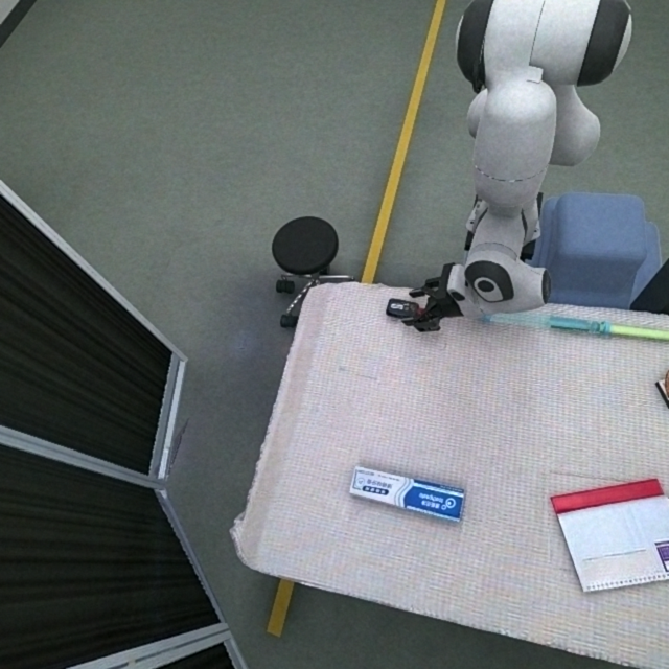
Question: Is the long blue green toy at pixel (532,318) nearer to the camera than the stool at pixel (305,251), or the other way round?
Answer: The long blue green toy.

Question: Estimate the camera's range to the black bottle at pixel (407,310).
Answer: Approximately 117.4 cm.

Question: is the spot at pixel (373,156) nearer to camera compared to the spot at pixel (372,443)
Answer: Nope.

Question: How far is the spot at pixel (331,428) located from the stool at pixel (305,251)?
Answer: Approximately 87.1 cm.

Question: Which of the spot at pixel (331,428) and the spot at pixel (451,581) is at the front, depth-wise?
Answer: The spot at pixel (451,581).

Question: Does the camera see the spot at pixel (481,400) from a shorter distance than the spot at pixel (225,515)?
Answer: Yep.

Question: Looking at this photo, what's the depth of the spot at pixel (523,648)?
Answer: Approximately 144.4 cm.

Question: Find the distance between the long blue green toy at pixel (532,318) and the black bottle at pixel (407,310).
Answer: Approximately 29.1 cm.

